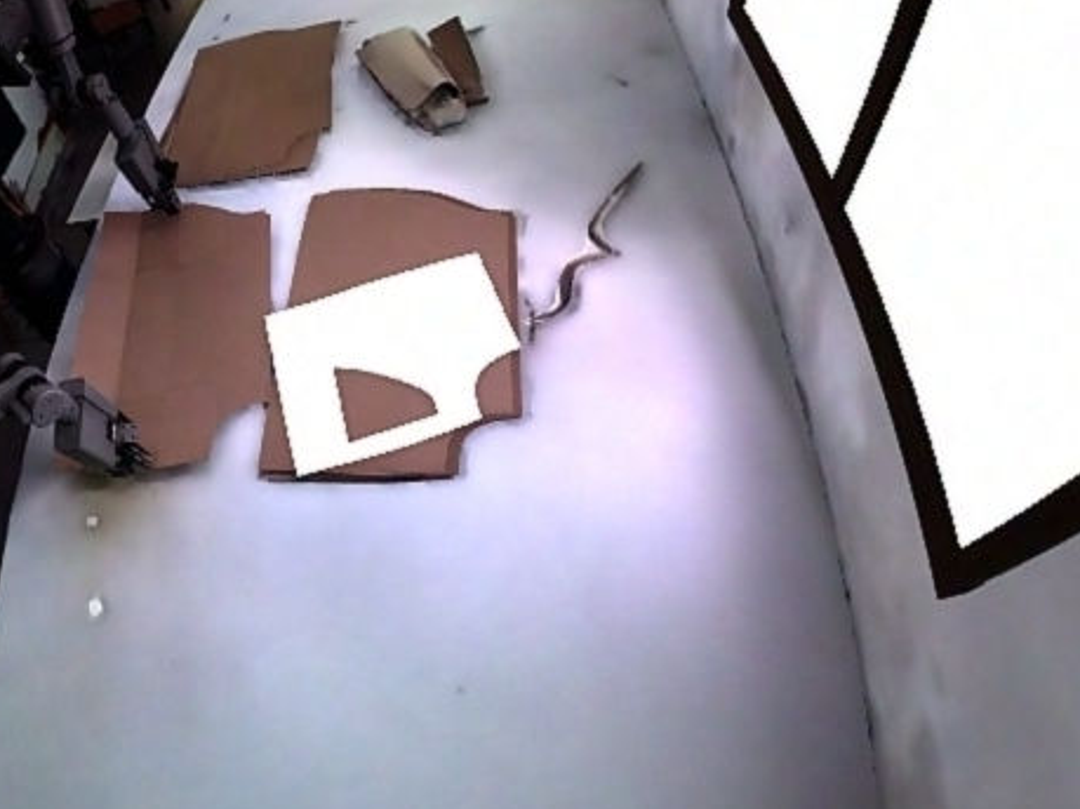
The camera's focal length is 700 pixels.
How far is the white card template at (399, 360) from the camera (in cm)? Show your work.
Physical size ≈ 37.1 cm
Opposite edges: (280, 397), (510, 326)
Apparent size = √((510 - 280)² + (397 - 326)²) = 241 px
Distance from the camera = focal length · physical size / apparent size = 700 · 37.1 / 241 = 107.8 cm
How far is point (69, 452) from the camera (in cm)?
74.7
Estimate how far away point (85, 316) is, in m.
1.07
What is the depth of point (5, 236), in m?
1.02
